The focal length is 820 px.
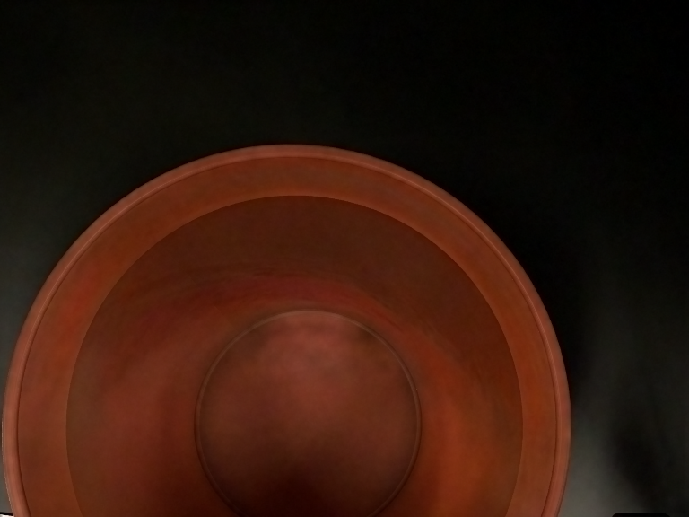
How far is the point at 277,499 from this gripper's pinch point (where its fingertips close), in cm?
6.9

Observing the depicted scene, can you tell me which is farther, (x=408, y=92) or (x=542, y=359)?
(x=408, y=92)

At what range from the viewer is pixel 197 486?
174 millimetres

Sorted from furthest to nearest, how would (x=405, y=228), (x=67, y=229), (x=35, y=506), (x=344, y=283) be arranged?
(x=67, y=229)
(x=344, y=283)
(x=405, y=228)
(x=35, y=506)

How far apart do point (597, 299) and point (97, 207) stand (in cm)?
12.4

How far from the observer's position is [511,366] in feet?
0.416

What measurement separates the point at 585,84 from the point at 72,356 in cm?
14.7

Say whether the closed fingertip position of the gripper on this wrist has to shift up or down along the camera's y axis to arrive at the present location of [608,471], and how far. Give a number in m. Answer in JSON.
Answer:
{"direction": "down", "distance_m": 0.020}

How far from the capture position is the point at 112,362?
13.9cm

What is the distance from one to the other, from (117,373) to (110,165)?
7.8cm

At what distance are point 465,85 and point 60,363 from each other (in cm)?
13.0

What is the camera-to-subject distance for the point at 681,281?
0.199 metres

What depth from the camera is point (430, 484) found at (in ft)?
0.542

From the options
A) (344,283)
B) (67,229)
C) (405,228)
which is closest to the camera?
(405,228)

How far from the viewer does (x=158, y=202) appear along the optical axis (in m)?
0.118

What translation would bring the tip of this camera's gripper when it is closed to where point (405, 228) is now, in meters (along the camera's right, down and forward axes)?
(0.019, -0.034, 0.013)

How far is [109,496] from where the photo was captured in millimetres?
133

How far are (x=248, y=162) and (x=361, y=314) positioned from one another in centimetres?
7.5

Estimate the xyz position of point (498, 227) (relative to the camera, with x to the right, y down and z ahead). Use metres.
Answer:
(0.038, -0.008, 0.201)

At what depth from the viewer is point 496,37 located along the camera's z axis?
0.698 feet

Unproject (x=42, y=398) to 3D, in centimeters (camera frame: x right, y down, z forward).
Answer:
(-4.3, 2.0, 11.6)

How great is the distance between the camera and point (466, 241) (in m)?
0.119

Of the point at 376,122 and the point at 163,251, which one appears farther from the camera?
the point at 376,122

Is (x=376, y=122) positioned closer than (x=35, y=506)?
No

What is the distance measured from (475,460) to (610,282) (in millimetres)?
75

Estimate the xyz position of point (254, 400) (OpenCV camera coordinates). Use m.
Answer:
(-0.021, 0.033, 0.188)

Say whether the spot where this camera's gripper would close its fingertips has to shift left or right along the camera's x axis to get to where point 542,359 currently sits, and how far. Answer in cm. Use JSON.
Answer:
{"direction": "right", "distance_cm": 3.6}
